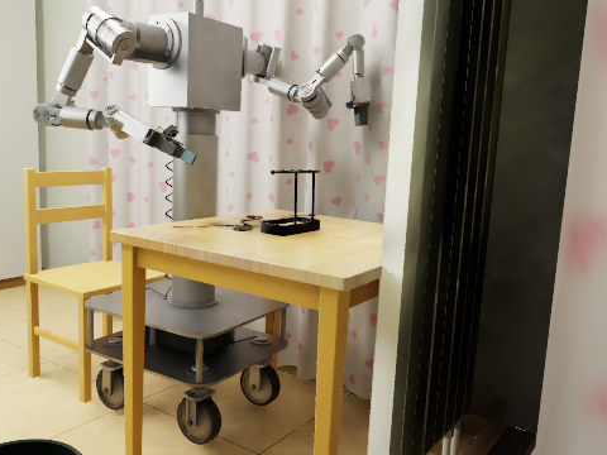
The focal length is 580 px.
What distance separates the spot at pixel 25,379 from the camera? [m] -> 2.40
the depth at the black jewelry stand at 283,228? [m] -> 1.71
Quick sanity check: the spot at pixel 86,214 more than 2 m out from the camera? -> Yes.
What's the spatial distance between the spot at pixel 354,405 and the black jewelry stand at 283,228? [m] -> 0.96
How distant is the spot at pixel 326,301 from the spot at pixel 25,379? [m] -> 1.68
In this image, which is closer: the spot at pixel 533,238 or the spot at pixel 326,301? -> spot at pixel 326,301
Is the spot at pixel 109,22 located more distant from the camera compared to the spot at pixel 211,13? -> No.
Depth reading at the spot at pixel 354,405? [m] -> 2.31
